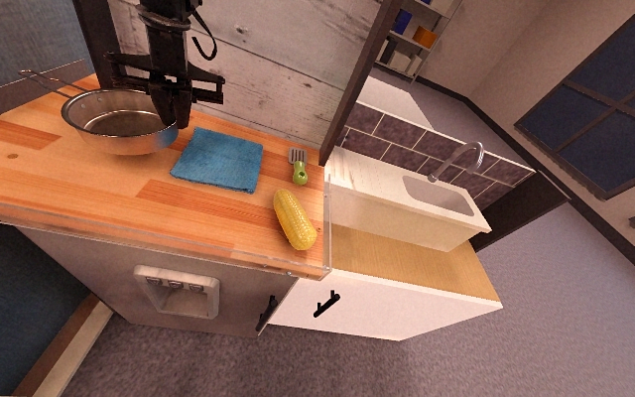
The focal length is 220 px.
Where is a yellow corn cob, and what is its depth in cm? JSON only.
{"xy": [305, 239], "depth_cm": 24.1}
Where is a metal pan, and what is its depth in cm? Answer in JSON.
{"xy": [113, 109], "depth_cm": 26.4}
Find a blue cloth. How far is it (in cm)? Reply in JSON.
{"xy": [239, 171], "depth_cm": 30.5}
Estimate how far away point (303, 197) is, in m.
0.323
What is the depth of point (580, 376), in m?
0.937
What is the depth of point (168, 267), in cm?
30.1
